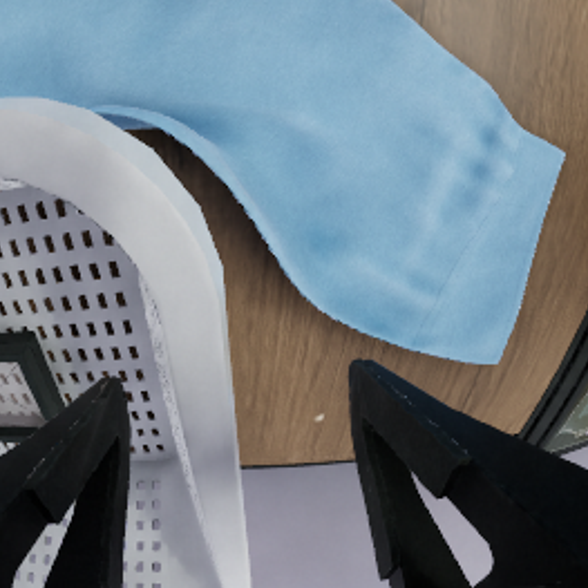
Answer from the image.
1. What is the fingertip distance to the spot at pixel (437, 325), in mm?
155
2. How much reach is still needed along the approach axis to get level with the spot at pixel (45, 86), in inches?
3.7
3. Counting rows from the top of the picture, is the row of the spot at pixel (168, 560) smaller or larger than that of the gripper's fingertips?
Larger.
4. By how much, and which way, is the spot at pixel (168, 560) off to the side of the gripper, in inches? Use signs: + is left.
1.6
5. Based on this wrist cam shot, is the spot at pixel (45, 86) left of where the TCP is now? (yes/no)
Yes.
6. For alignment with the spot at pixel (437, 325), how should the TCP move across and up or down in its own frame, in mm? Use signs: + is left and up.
(-113, -51)
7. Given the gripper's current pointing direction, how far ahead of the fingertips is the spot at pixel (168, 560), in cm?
2.7
